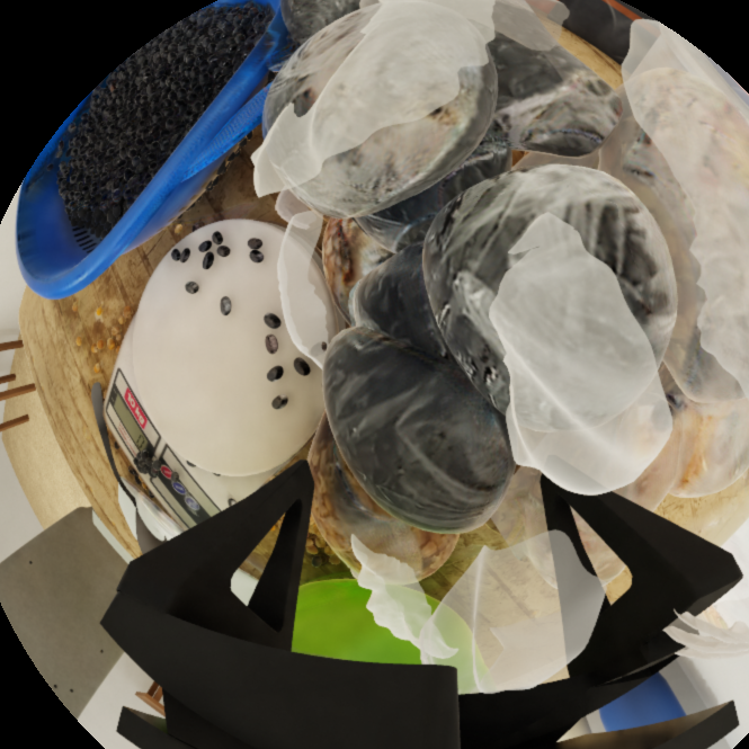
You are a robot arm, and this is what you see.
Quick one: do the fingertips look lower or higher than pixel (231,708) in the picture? higher
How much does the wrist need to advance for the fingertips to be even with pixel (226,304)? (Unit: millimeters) 63mm
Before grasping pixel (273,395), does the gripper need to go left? yes
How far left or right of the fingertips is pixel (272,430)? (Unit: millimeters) 83mm left
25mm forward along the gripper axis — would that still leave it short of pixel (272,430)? yes
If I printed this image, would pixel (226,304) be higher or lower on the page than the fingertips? higher
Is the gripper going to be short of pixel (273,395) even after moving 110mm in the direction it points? no
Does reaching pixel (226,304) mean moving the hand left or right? left
